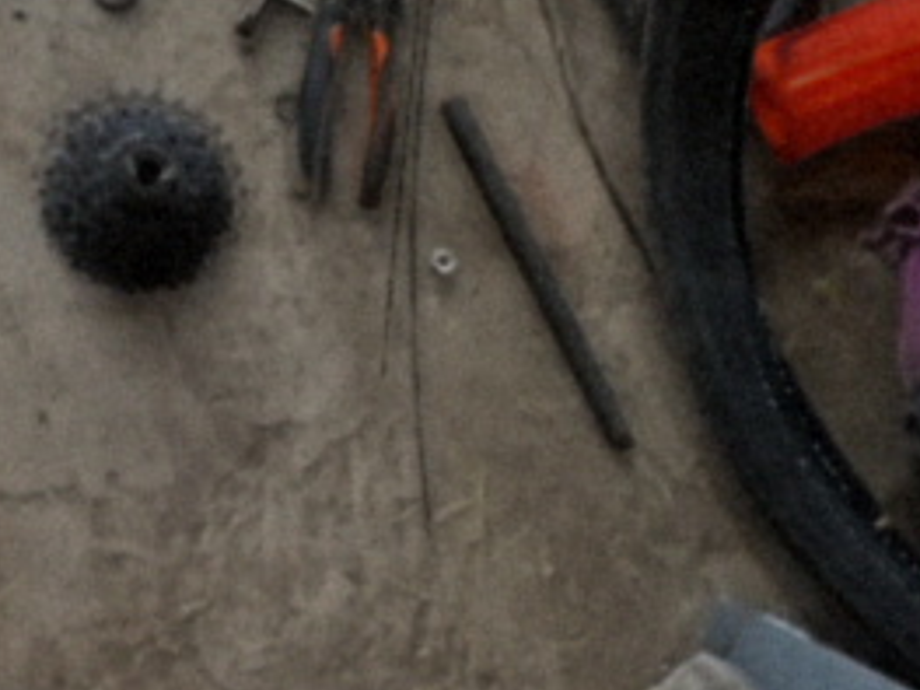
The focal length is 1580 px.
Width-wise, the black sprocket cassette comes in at 9.8 cm.
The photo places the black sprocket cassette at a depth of 82.3 cm.
